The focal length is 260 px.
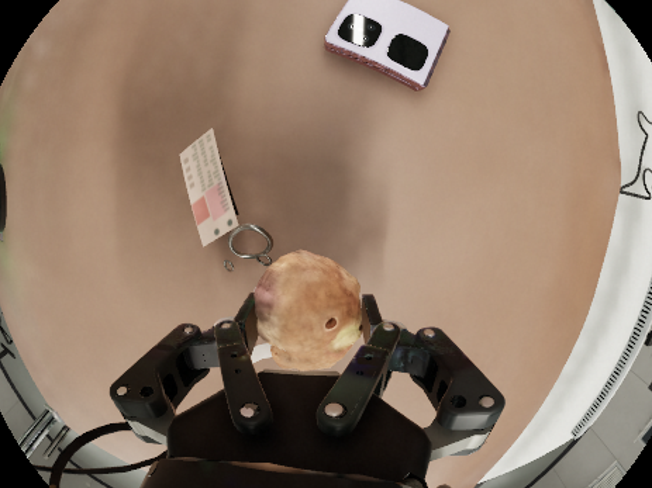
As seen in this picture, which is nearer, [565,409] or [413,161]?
[413,161]

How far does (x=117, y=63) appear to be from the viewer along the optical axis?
0.508 feet

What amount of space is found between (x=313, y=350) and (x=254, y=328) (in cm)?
3.6

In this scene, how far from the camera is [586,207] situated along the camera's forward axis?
189mm

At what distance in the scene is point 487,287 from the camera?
216 millimetres

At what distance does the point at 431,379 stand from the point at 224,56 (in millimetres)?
269

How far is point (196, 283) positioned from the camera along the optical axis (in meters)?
0.212

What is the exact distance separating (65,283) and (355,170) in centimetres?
39.3

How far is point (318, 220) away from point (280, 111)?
92 mm

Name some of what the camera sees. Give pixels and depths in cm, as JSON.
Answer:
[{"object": "plush keychain", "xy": [326, 298], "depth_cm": 12.9}]

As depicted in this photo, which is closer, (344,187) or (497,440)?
(344,187)

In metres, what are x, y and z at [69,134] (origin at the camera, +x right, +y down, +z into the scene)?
(-0.300, -0.130, 0.169)

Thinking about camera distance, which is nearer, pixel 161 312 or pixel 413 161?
pixel 413 161

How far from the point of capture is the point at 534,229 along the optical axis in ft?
0.663

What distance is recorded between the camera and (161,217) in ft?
0.646

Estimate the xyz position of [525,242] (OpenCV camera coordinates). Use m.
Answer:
(0.205, -0.003, 0.205)

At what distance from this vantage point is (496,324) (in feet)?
0.748

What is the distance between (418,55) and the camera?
0.150 metres
